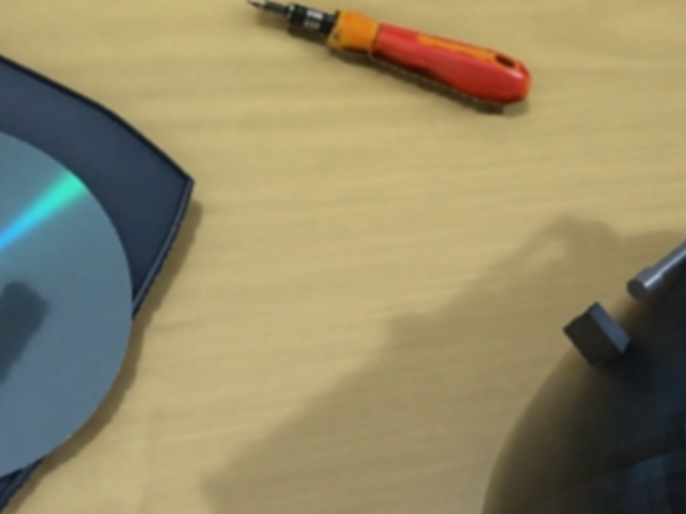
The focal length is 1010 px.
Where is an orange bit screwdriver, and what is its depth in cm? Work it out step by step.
Pixel: (456, 57)
Endpoints: (259, 0), (528, 89)
Size in the image = √((528 − 259)² + (89 − 0)²) = 283 px
True size ≈ 10.8 cm
Depth = focal length × true size / size in the image = 1010 × 10.8 / 283 = 38.5 cm
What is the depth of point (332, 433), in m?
0.334
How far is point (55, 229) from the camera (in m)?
0.321
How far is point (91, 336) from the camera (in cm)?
31.2
